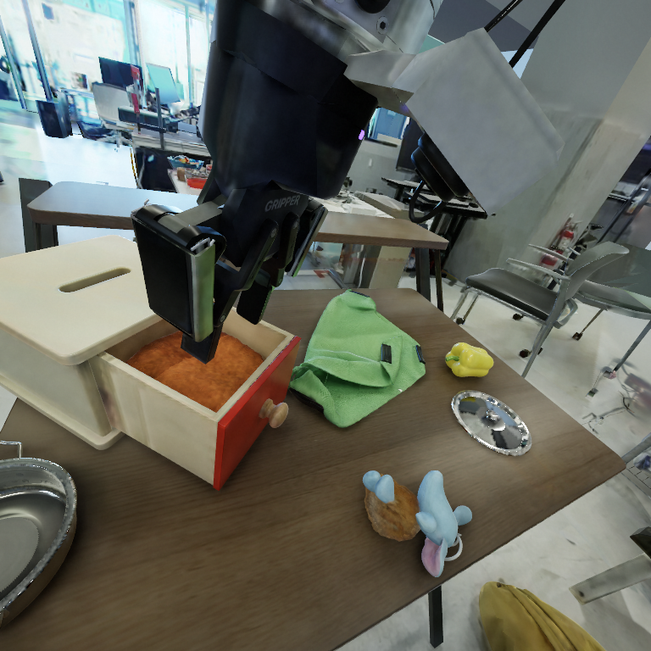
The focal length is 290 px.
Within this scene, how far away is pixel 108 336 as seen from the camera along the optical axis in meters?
0.204

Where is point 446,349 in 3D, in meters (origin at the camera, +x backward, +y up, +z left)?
(-0.489, -0.041, -0.203)

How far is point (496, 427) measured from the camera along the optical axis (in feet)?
1.173

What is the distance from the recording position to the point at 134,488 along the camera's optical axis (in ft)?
0.749

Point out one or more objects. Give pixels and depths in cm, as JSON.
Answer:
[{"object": "silver pot lid", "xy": [471, 408], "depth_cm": 37.9}, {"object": "toy", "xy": [386, 509], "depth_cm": 22.4}, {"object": "yellow bell pepper", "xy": [464, 353], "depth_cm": 41.4}, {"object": "green cloth", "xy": [336, 382], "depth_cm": 36.9}]

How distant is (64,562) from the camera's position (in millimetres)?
187

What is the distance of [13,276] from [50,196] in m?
0.182

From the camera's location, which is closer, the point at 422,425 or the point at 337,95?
the point at 337,95

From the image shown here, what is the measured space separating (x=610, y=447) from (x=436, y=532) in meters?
1.812

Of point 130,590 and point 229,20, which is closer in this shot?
point 229,20

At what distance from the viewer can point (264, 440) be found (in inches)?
11.22

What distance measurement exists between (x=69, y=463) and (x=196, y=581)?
0.141m

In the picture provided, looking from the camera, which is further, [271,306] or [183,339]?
[271,306]

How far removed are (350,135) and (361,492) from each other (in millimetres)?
271

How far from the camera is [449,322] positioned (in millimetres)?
573

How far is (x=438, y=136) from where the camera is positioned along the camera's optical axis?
0.075m

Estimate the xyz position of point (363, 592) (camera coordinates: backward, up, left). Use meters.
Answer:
(-0.205, -0.189, -0.027)

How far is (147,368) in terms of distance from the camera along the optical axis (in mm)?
233
